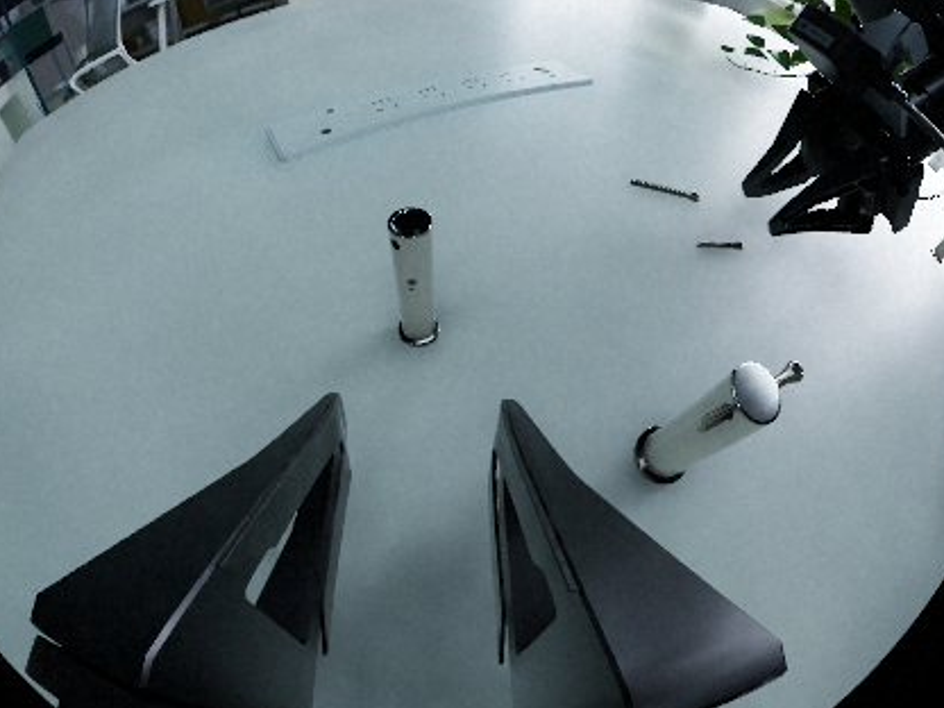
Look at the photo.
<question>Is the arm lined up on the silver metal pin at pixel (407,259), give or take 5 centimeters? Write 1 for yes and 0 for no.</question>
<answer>1</answer>
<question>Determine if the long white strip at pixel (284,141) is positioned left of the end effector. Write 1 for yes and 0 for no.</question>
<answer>1</answer>
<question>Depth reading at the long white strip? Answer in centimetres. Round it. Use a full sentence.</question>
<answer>By my estimate, the long white strip is 25 centimeters from the camera.</answer>
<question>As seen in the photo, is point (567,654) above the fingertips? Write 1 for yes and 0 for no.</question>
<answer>0.</answer>
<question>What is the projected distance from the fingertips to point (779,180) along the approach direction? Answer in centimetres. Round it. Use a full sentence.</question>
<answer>Along the tool axis, point (779,180) sits beyond the tool tip by 14 centimeters.</answer>
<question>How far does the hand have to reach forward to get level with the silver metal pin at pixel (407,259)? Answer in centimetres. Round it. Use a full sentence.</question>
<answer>For the fingertips to be even with the silver metal pin at pixel (407,259), the arm must advance 5 centimeters.</answer>
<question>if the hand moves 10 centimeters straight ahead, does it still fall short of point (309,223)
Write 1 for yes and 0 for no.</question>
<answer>1</answer>
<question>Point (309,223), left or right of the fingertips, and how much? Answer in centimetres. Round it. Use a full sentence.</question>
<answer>The left/right displacement of point (309,223) relative to the tool tip is 7 centimeters to the left.</answer>
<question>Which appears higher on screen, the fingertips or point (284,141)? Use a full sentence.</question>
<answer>In the camera image, point (284,141) appears higher than the fingertips.</answer>
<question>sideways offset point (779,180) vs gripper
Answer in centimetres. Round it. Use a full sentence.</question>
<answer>The arm's lateral step to align the jaws with point (779,180) is 22 centimeters to the right.</answer>
